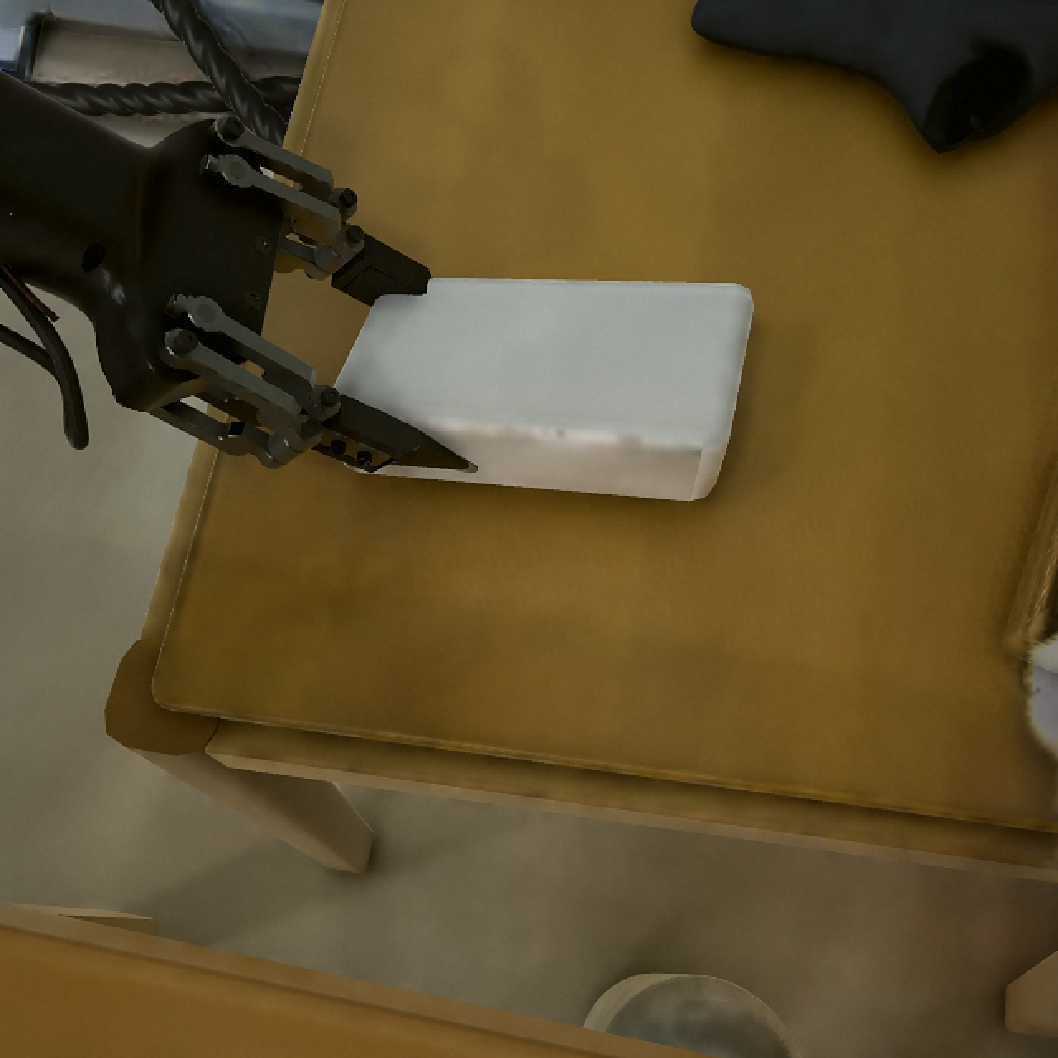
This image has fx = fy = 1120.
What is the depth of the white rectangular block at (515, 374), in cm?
37.1
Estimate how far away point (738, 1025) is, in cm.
49.8
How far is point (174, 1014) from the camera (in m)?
0.070
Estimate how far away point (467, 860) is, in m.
0.789
